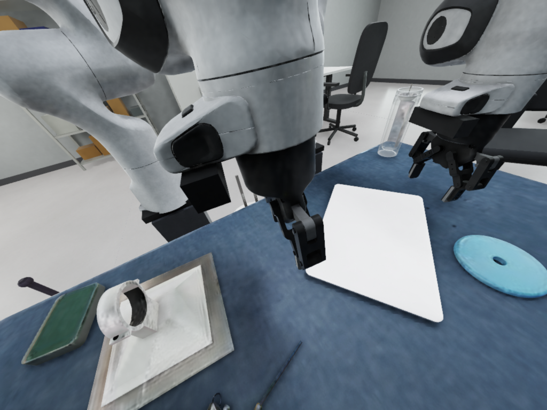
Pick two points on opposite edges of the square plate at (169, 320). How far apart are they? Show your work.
Real size ≈ 15.9 cm
Edges: (131, 280), (169, 390)
Apparent size = √((169 - 131)² + (390 - 280)²) = 116 px
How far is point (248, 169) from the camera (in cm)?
14.4
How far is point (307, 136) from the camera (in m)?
0.121
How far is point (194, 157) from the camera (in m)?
0.113
